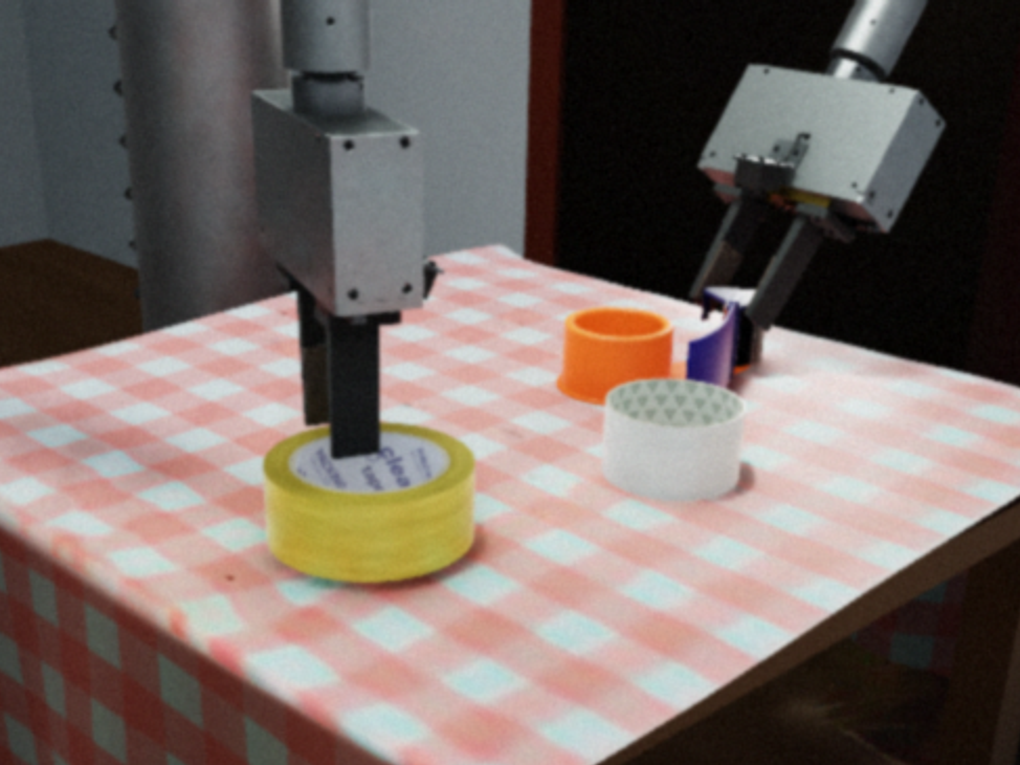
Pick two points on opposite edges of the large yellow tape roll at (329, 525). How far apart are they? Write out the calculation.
Actual size: about 10.5 cm
Edge pixels: (266, 508), (475, 496)
Apparent size = sqrt((475 - 266)^2 + (508 - 496)^2) = 209 px
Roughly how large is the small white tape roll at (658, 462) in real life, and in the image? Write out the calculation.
Actual size: about 7.8 cm
Edge pixels: (603, 436), (741, 443)
Apparent size = sqrt((741 - 603)^2 + (443 - 436)^2) = 138 px
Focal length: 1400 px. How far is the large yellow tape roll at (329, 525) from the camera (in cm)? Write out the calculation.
Depth = focal length * actual size / apparent size = 1400 * 10.5 / 209 = 70.3 cm
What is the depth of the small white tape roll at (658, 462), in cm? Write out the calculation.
Depth = focal length * actual size / apparent size = 1400 * 7.8 / 138 = 79.1 cm
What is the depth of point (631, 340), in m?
0.904
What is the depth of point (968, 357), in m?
1.879
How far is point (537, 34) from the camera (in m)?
2.398
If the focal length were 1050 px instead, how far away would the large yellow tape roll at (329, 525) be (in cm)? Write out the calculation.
Depth = focal length * actual size / apparent size = 1050 * 10.5 / 209 = 52.8 cm
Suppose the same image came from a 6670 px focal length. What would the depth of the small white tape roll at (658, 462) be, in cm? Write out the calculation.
Depth = focal length * actual size / apparent size = 6670 * 7.8 / 138 = 377.0 cm
